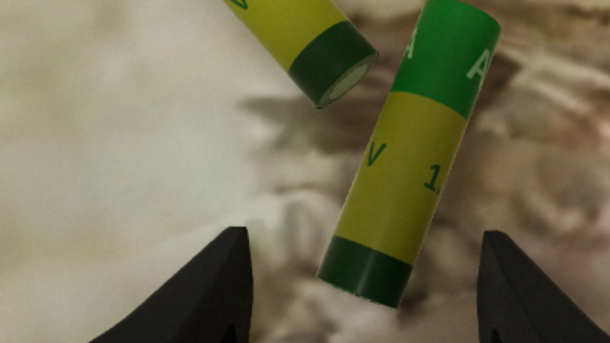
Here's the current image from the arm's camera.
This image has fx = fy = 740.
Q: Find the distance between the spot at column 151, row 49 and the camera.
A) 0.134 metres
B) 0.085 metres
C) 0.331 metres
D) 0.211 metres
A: A) 0.134 metres
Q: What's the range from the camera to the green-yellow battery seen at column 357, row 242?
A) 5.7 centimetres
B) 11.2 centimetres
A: B) 11.2 centimetres
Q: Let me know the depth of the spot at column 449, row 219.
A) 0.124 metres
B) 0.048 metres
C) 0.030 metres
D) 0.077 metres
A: A) 0.124 metres
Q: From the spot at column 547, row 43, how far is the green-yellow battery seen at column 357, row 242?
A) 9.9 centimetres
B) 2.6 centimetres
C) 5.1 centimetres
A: C) 5.1 centimetres
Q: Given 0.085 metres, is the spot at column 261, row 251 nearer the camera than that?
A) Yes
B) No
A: B) No
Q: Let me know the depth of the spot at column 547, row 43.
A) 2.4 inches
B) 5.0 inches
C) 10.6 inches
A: B) 5.0 inches
